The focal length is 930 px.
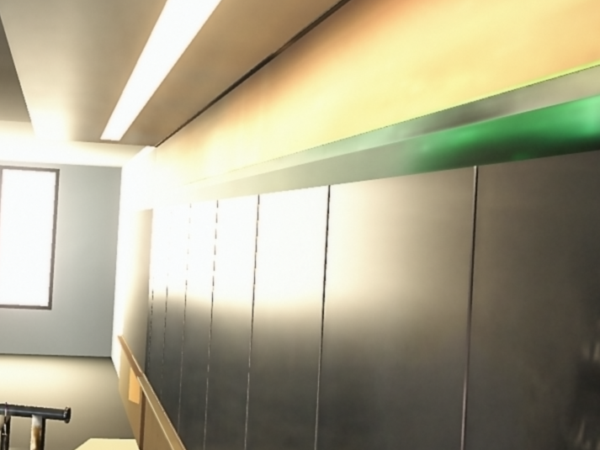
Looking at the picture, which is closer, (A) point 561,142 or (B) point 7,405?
(A) point 561,142

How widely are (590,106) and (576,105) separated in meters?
0.040

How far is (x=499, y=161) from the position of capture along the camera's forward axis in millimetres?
1828

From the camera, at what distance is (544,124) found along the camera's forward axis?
1670 mm

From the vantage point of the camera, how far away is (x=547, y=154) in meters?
1.656

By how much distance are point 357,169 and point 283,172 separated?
2.950 ft

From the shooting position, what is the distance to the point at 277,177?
3632 millimetres

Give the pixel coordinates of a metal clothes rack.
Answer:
[39, 431]

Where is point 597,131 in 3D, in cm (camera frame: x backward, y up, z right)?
(-151.0, 14.7, 46.4)

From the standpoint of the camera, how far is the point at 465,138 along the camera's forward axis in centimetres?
198.0

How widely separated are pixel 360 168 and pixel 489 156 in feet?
2.614

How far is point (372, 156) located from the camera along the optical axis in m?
2.549

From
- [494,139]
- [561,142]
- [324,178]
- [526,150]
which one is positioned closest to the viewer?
[561,142]

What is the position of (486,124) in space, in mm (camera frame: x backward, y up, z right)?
(-1888, 199, 368)

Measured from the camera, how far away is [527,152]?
1.725 m

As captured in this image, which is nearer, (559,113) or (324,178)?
(559,113)

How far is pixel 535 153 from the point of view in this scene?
169.6 centimetres

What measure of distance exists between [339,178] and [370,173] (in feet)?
0.936
